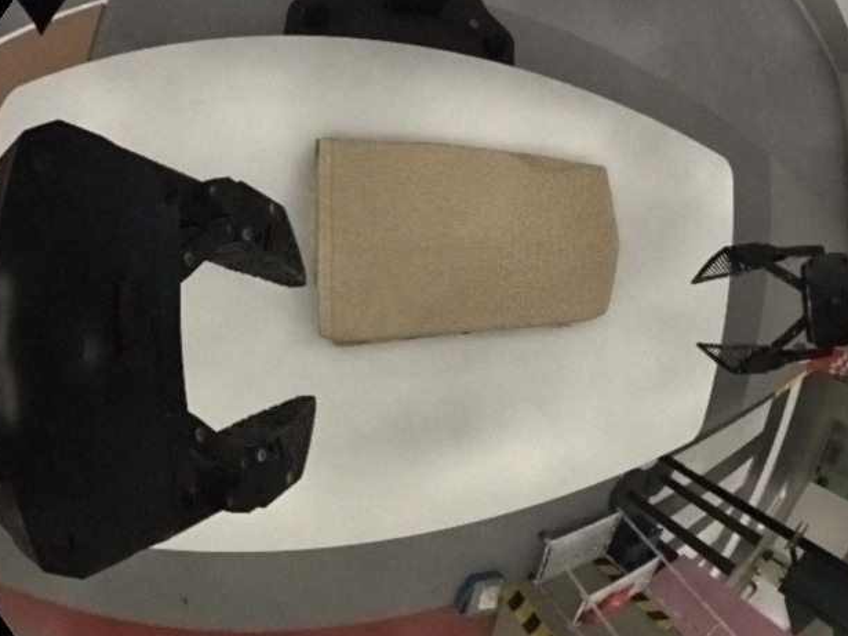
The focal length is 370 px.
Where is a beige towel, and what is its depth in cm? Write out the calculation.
Pixel: (505, 266)
Edge pixels: (464, 146), (464, 333)
Size in the image = 333 - 146 = 187 px
Real size ~ 19.0 cm
Distance = focal length * real size / size in the image = 370 * 19.0 / 187 = 37.6 cm
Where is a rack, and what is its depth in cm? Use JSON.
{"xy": [610, 588], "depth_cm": 135.1}
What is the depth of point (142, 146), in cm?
24.9
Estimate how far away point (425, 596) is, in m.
1.54
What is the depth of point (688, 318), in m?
0.55
